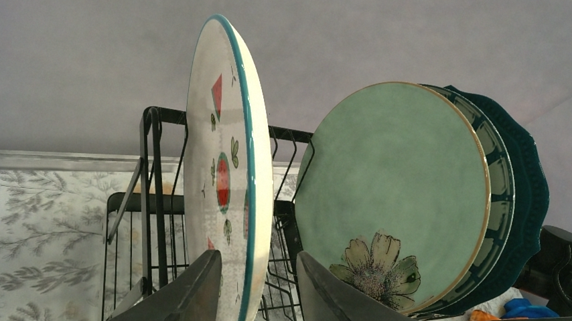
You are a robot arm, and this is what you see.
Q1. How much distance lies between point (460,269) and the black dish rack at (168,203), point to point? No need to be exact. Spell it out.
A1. thirty-seven centimetres

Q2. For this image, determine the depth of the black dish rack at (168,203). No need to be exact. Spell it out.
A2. forty-seven centimetres

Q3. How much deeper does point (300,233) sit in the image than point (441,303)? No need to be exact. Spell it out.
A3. ten centimetres

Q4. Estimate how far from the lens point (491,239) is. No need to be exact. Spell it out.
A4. twenty-five centimetres

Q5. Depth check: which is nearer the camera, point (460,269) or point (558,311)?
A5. point (460,269)

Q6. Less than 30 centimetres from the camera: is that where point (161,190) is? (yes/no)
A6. yes

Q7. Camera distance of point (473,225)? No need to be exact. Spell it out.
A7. twenty-three centimetres

